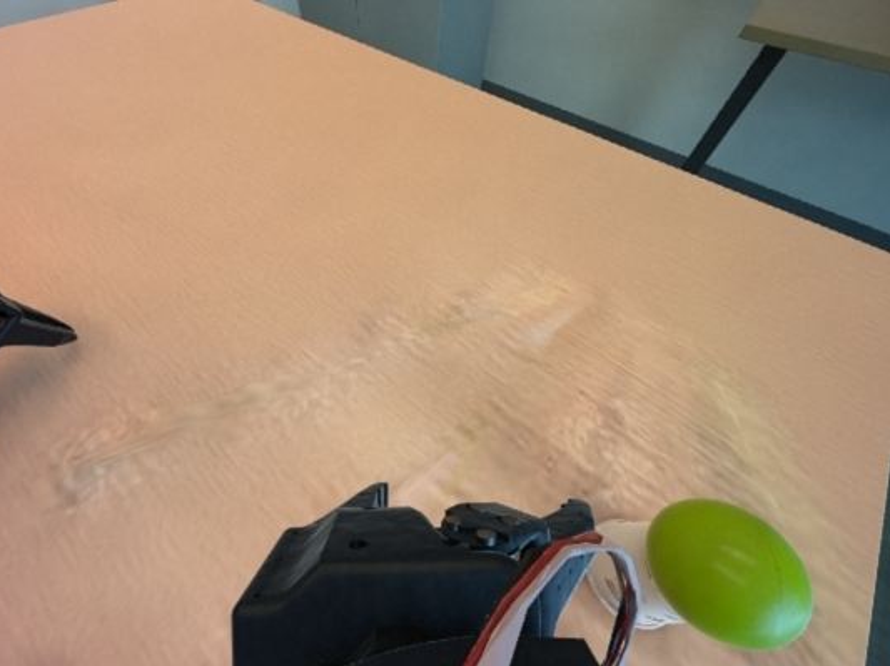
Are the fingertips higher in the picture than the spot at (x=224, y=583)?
Yes.
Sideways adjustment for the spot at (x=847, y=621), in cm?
28.0 centimeters right or so.
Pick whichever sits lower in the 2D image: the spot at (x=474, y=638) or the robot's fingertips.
In the 2D image, the spot at (x=474, y=638) appears lower than the robot's fingertips.
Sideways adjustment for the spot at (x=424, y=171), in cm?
1.6 centimeters right or so.
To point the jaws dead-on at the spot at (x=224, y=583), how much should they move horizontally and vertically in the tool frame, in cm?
The gripper should go 12.6 centimeters left and 9.0 centimeters down.
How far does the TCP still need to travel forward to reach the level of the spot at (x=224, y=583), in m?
Around 0.070 meters to go.
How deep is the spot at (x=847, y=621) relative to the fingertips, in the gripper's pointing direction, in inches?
Still 2.6 inches.
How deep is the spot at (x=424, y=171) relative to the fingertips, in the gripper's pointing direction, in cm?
Roughly 32.5 centimeters.
